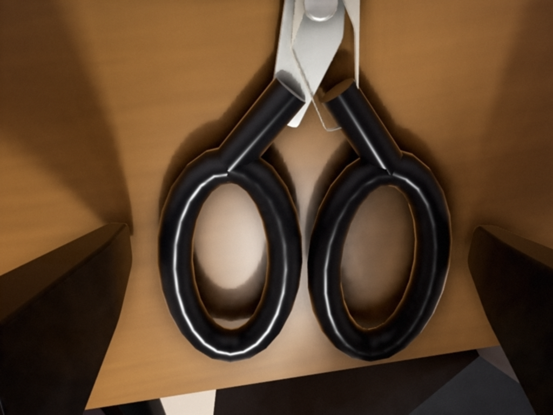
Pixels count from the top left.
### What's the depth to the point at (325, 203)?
about 10.8 centimeters

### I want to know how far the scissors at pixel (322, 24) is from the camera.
about 9.4 centimeters

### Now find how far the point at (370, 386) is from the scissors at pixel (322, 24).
about 12.3 centimeters

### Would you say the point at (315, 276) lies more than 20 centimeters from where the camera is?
no

